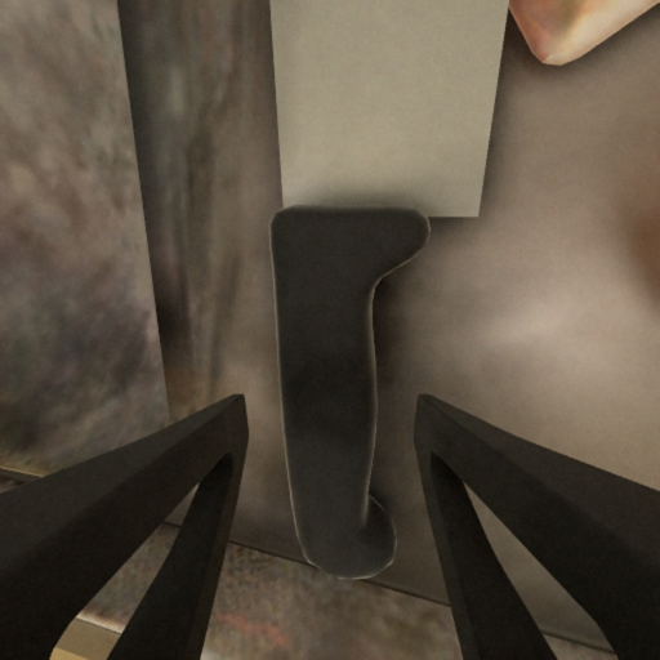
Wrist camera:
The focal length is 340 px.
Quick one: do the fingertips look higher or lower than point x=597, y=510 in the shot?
Higher.
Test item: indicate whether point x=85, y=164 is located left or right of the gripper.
left
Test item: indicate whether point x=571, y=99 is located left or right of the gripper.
right
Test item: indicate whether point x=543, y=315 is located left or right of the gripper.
right
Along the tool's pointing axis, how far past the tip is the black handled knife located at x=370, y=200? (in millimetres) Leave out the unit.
11
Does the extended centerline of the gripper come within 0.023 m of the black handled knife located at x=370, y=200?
No.
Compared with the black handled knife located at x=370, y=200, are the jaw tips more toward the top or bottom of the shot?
Bottom.
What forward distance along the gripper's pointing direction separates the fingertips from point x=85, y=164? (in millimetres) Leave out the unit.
8
